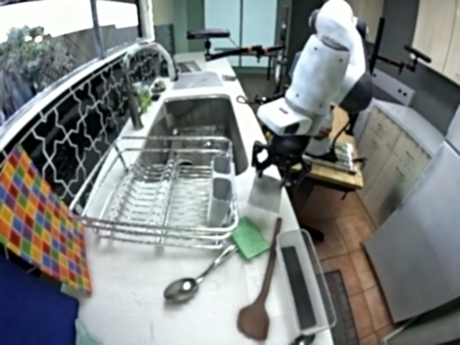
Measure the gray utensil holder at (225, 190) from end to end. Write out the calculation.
True size ≈ 18.2 cm
Endpoints: (221, 227), (223, 156)
Size in pixels = √((223 - 221)² + (227 - 156)²) = 71 px
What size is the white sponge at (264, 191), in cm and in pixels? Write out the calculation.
True size ≈ 7.1 cm
Endpoints: (251, 188), (280, 196)
Size in pixels = √((280 - 251)² + (196 - 188)²) = 30 px
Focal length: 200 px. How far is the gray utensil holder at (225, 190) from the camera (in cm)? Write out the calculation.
Distance = focal length · true size / size in pixels = 200 · 18.2 / 71 = 51.3 cm
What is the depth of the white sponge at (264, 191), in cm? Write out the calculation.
Distance = focal length · true size / size in pixels = 200 · 7.1 / 30 = 47.3 cm
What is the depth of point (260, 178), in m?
0.469
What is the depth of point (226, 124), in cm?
127.0
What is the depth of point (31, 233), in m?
0.224
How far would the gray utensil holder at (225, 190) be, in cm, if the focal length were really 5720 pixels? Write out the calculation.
Distance = focal length · true size / size in pixels = 5720 · 18.2 / 71 = 1466.3 cm
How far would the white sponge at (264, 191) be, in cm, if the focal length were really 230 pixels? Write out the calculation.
Distance = focal length · true size / size in pixels = 230 · 7.1 / 30 = 54.4 cm
